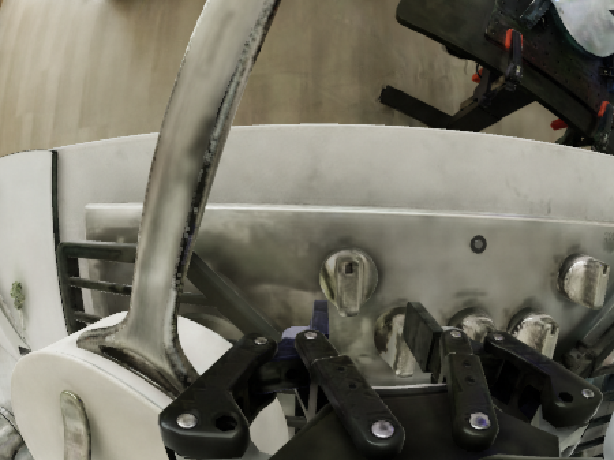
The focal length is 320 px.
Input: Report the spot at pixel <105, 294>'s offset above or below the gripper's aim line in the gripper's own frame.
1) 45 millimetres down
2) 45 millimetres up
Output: 1) 45 millimetres down
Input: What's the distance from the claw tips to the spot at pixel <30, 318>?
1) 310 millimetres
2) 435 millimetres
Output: 2) 435 millimetres
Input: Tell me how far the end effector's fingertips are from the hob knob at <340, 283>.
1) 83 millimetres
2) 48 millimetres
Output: 2) 48 millimetres
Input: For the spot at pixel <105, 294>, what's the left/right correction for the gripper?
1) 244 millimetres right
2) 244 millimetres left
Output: 2) 244 millimetres left
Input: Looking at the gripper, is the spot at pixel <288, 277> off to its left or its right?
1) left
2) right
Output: 1) left
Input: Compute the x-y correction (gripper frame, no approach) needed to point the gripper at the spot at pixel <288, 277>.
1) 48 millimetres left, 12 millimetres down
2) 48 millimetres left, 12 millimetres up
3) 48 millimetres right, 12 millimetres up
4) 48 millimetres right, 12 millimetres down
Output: 1) 48 millimetres left, 12 millimetres down
